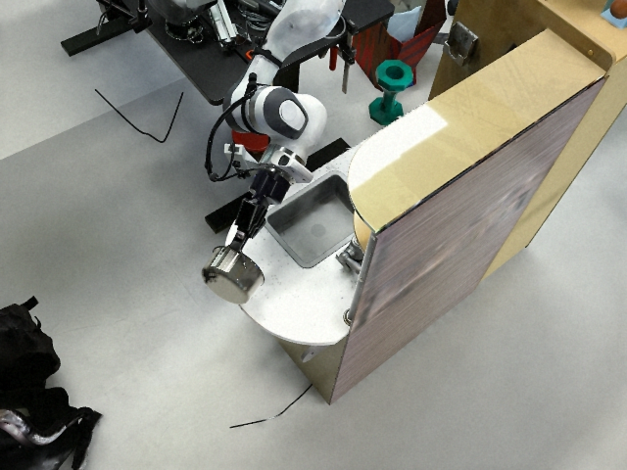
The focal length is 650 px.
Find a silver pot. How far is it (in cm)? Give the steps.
Position in the image: (245, 278)
Endpoints: (210, 256), (253, 294)
Size in the image = √((253 − 210)² + (294 − 256)²) = 57 px
Real size ≈ 11.9 cm
Depth = focal length × real size ÷ size in the image = 650 × 11.9 ÷ 57 = 135.7 cm
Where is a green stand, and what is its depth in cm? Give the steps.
Position in the image: (381, 107)
Endpoints: (384, 125), (397, 59)
Size in the image = √((397 − 384)² + (125 − 59)²) = 67 px
Real size ≈ 24.8 cm
Depth = focal length × real size ÷ size in the image = 650 × 24.8 ÷ 67 = 240.6 cm
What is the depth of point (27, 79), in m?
2.476
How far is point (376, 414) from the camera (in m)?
1.898
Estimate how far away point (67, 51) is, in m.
2.522
